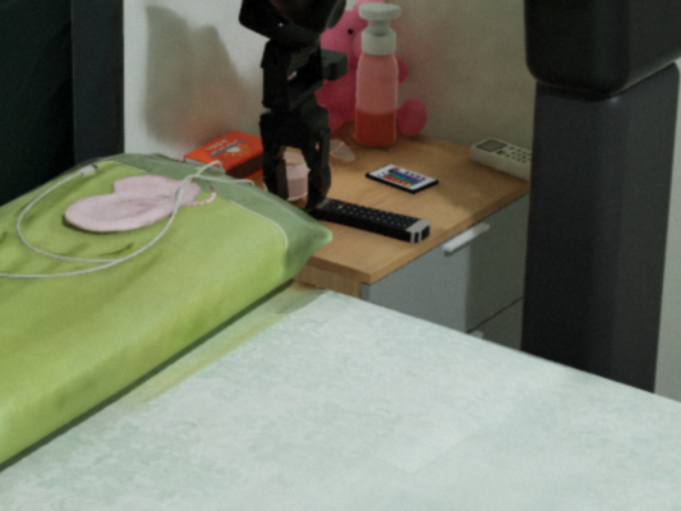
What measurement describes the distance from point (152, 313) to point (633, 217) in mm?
744

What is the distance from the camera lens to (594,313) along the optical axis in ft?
11.315

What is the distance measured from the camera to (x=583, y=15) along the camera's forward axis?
3.268 meters

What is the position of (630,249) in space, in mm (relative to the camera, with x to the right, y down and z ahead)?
(384, -8, 3448)

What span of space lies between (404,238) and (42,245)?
68.5 cm

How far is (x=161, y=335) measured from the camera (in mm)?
3022

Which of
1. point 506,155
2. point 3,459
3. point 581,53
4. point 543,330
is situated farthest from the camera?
point 506,155

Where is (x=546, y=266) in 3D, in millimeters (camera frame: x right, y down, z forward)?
(274, 14, 3468)

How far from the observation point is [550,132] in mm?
3392

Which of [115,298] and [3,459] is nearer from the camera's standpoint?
[3,459]

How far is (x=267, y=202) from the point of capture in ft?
10.749

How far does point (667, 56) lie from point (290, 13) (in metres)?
0.503

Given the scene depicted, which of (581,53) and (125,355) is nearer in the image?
(125,355)

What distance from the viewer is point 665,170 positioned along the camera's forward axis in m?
3.468

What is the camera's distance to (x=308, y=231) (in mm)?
3273

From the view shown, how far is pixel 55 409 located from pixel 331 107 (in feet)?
4.051

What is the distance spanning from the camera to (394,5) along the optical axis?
389.5 centimetres
